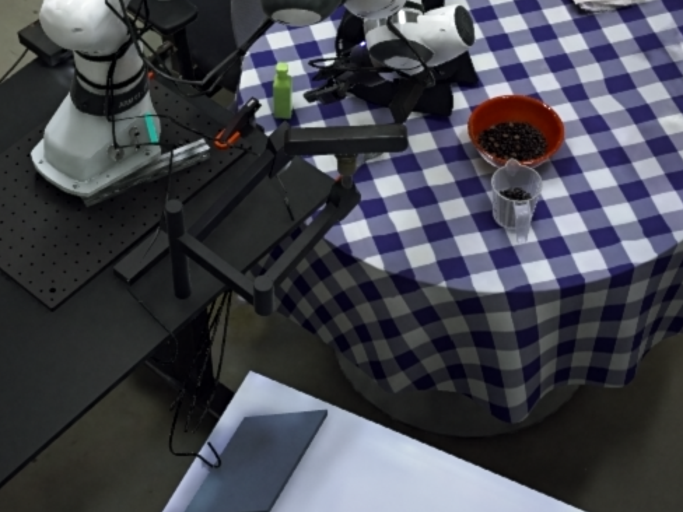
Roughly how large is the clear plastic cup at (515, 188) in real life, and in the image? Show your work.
True span ~ 11.0 cm
Opposite edges: (504, 227), (522, 165)
Span in the image = sqrt((522 - 504)**2 + (227 - 165)**2) = 65 px
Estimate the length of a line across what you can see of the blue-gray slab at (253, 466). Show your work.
True span ~ 11.2 cm
Opposite edges: (224, 448), (284, 486)
Span in the image = sqrt((284 - 224)**2 + (486 - 448)**2) = 71 px
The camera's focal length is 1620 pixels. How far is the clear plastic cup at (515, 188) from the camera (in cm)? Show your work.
Depth = focal length * true span / span in the image = 1620 * 11.0 / 65 = 274.2 cm
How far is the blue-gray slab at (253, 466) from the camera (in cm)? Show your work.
Depth = focal length * true span / span in the image = 1620 * 11.2 / 71 = 255.5 cm
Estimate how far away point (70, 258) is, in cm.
256.4
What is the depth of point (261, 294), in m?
2.28
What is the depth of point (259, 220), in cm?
260.3
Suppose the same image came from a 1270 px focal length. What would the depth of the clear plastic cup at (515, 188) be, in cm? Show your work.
Depth = focal length * true span / span in the image = 1270 * 11.0 / 65 = 214.9 cm
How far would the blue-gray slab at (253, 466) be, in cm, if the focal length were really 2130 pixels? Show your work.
Depth = focal length * true span / span in the image = 2130 * 11.2 / 71 = 336.0 cm
